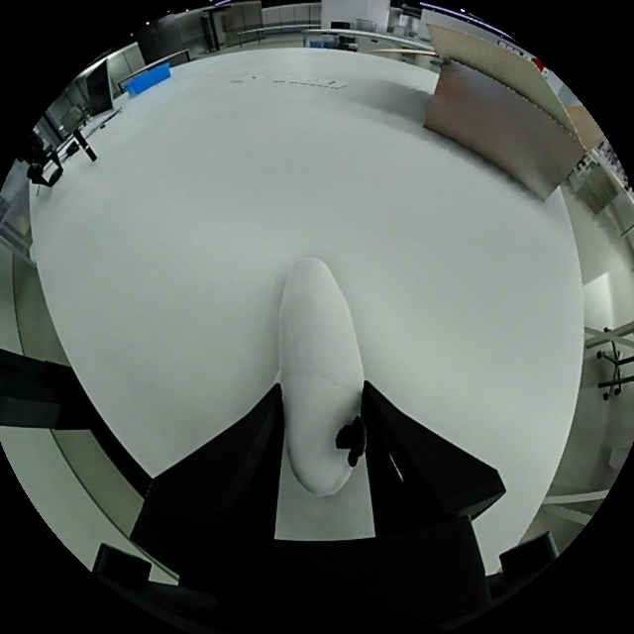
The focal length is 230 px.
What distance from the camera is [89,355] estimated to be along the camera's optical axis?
0.457ft

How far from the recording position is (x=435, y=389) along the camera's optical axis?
0.134 meters

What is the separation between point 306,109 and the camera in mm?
248

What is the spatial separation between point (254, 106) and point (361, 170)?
251 millimetres

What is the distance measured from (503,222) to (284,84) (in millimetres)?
462

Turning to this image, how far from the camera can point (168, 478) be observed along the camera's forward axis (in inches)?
1.45

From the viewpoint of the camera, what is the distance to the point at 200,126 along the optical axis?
246 millimetres

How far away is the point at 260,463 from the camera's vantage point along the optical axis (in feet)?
0.271

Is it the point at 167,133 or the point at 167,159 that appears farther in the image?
the point at 167,133

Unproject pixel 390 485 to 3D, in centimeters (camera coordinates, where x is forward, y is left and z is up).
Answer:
(7.5, -3.0, -6.8)

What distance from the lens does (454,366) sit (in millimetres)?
139

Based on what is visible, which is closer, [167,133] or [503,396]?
[503,396]

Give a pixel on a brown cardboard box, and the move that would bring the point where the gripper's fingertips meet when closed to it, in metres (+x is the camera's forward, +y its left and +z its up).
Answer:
[486,129], offset (0.072, -0.224, 0.286)

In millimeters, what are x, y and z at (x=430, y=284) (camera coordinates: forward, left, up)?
(157, -83, 24)

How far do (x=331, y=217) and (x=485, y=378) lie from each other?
0.171 meters

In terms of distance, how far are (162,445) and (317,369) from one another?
0.132m

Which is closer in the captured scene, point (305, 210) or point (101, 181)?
point (305, 210)

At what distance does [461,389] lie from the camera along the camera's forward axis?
0.438 ft
